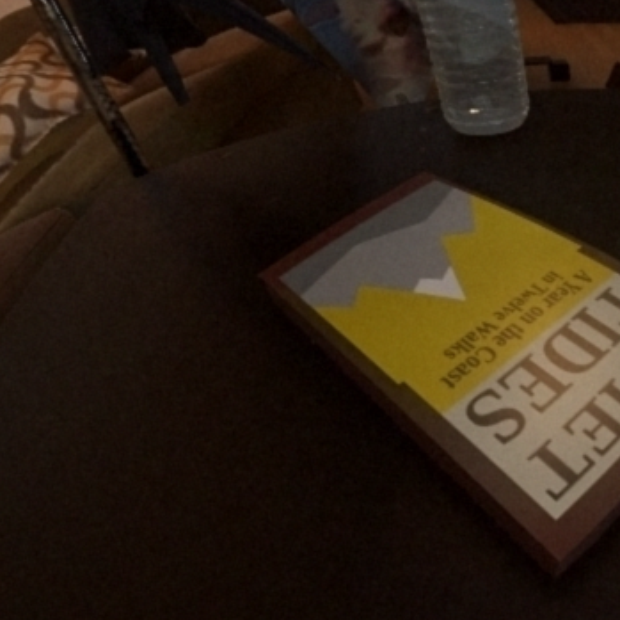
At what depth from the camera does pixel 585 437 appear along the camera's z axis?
121mm

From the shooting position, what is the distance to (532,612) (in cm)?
10.9

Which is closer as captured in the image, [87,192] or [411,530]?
[411,530]

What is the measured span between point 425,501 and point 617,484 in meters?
0.062

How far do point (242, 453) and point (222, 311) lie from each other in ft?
0.315

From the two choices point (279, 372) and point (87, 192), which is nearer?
point (279, 372)

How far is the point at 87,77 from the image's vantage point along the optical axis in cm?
44.8

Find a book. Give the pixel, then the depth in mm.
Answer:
[564, 430], 126 mm

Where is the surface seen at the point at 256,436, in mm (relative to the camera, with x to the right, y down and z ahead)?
(-22, 50, 194)

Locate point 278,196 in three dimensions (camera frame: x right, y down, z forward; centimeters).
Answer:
(-2.3, -8.0, 34.4)

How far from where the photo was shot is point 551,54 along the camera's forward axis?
1.741 metres

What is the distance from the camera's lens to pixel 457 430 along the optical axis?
0.458 ft

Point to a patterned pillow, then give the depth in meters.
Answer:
[36,86], 0.849 meters

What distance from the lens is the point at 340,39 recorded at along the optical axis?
1.368 ft

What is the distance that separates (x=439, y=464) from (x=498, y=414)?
0.029 m

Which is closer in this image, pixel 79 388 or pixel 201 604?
pixel 201 604

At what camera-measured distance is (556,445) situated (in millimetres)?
124

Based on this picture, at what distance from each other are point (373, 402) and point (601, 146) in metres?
0.228

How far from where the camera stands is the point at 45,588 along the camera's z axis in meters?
0.179
